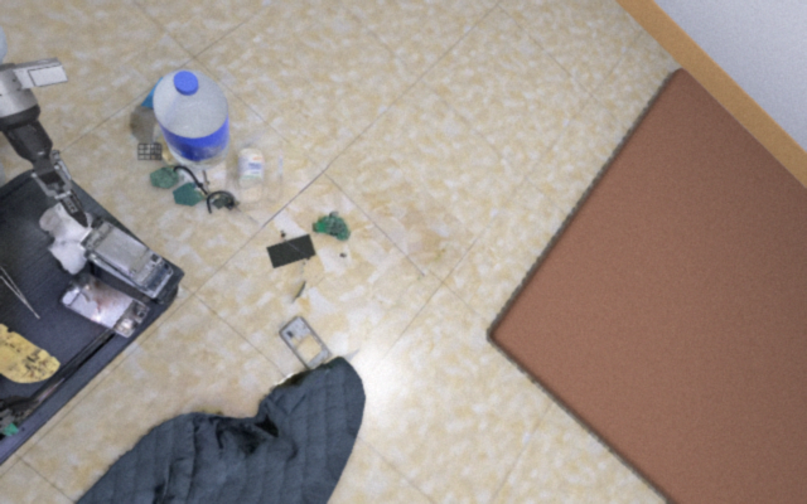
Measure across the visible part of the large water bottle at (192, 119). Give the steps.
True span ≈ 17.0 cm
Edges: (161, 131), (228, 106)
Apparent span = √((228 − 161)² + (131 − 106)²) = 72 px
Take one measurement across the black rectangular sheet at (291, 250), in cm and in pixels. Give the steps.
True span ≈ 12.1 cm
Edges: (270, 258), (311, 244)
Apparent span = √((311 − 270)² + (258 − 244)²) = 43 px
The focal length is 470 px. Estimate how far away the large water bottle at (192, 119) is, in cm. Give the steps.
Depth = focal length × true span ÷ apparent span = 470 × 17.0 ÷ 72 = 111.0 cm
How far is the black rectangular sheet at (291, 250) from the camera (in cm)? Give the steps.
Depth = focal length × true span ÷ apparent span = 470 × 12.1 ÷ 43 = 132.3 cm
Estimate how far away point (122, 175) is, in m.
1.26
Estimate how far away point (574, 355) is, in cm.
145.3
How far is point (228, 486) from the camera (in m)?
1.12
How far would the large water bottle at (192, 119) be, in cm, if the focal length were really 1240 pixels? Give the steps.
Depth = focal length × true span ÷ apparent span = 1240 × 17.0 ÷ 72 = 292.8 cm
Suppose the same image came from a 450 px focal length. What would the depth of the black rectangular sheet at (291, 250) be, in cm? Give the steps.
Depth = focal length × true span ÷ apparent span = 450 × 12.1 ÷ 43 = 126.6 cm
